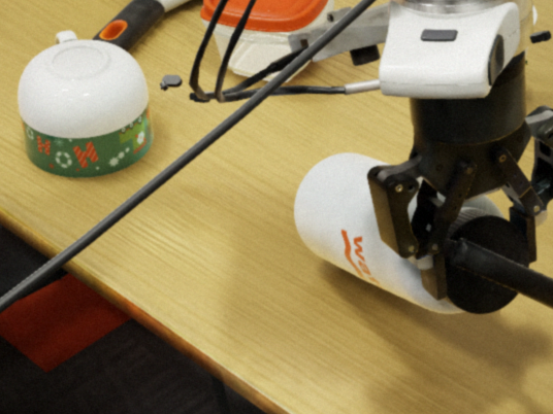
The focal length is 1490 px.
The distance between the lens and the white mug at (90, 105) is 130 centimetres.
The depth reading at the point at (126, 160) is 134 centimetres.
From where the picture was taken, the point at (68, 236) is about 127 centimetres away.
